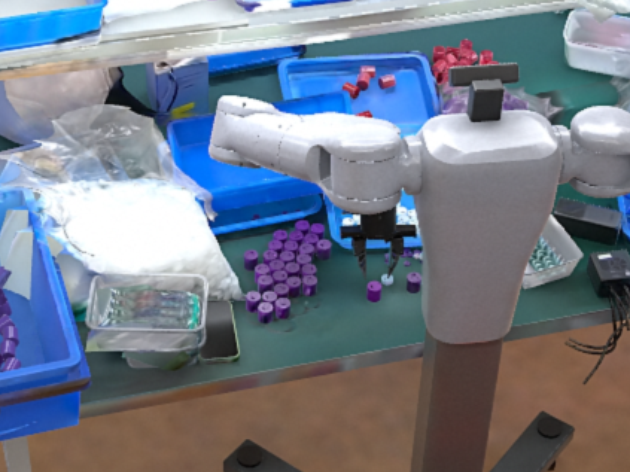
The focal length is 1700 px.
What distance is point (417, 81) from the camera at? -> Around 3.72 m
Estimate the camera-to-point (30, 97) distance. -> Around 3.46 m
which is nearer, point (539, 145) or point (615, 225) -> Point (539, 145)
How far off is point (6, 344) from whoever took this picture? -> Around 2.96 m
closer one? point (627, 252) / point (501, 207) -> Point (501, 207)
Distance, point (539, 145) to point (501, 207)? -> Around 0.12 m
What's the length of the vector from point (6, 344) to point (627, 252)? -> Around 1.19 m
